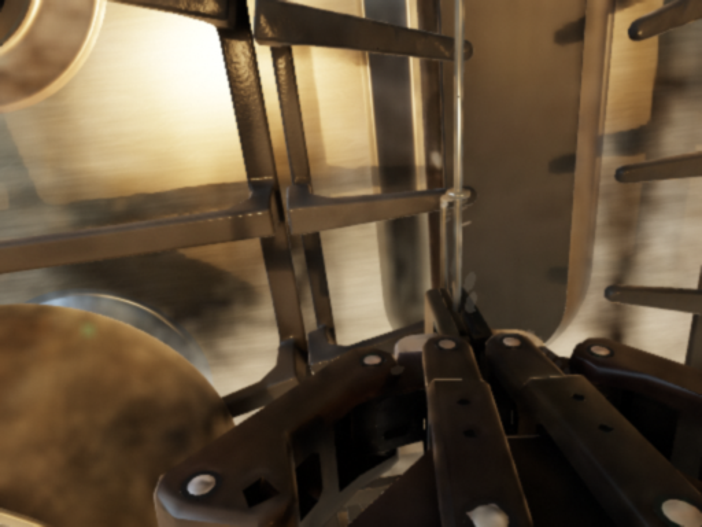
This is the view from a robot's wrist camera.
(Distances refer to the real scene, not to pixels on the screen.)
Query: How far off is point 374,250 from point 111,6? Round it.
Result: About 17cm.
Query: please estimate depth for point 350,284
Round it.
Result: About 30cm.
Query: Hey, which is nearer the camera, point 374,250 or point 111,6?
Result: Point 111,6.
